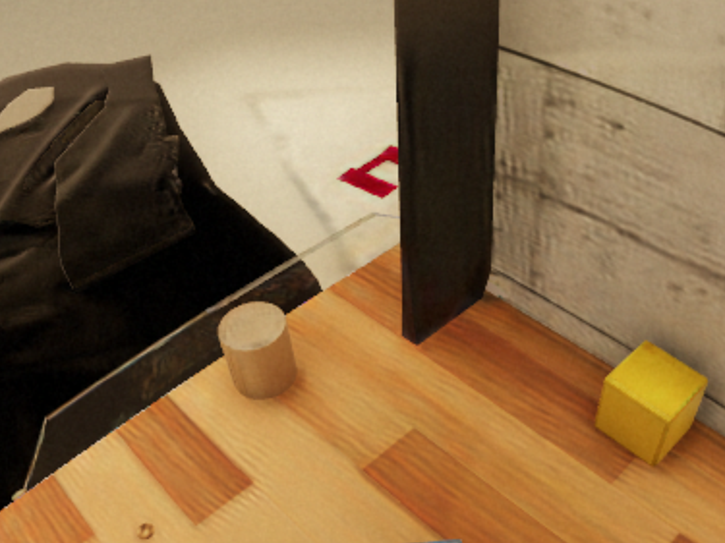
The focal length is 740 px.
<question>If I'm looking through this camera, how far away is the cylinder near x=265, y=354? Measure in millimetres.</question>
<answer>280 millimetres</answer>
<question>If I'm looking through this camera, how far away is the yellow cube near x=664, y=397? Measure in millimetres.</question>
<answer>241 millimetres</answer>
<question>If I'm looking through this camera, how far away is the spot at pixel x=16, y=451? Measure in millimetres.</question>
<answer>407 millimetres</answer>
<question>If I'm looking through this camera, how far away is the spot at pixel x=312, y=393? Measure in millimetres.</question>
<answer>296 millimetres</answer>
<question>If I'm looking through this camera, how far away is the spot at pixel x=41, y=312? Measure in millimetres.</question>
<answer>382 millimetres</answer>
